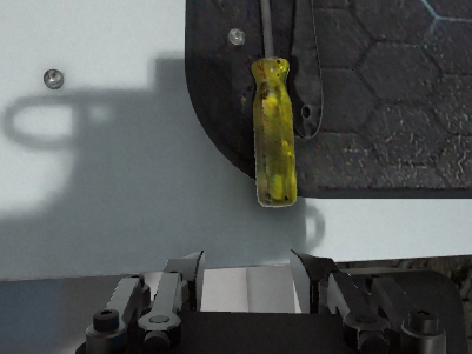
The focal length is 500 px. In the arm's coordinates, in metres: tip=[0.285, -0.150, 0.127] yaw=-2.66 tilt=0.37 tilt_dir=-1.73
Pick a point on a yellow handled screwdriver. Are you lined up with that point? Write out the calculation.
Yellow handled screwdriver: at (267, 133)
Going straight down, the gripper lands at: (225, 256)
Error right in the picture ≈ 0.019 m
Error up in the picture ≈ 0.067 m
Picture right, in the arm's axes = (cos(yaw), sin(yaw)) = (cos(-2.66), sin(-2.66)) = (-0.886, -0.463)
Picture up, in the arm's axes = (-sin(yaw), cos(yaw)) = (0.463, -0.886)
Move = error right × picture right + error up × picture up = 0.019 × (-0.886, -0.463) + 0.067 × (0.463, -0.886) = (0.014, -0.068) m
Target = tip + move = (0.285, -0.150) + (0.014, -0.068) = (0.299, -0.218) m
Distance to move = √(0.014² + (-0.068)²) = 0.069 m
Lined up (within 0.02 m)? 0.069 ≥ 0.02, so no
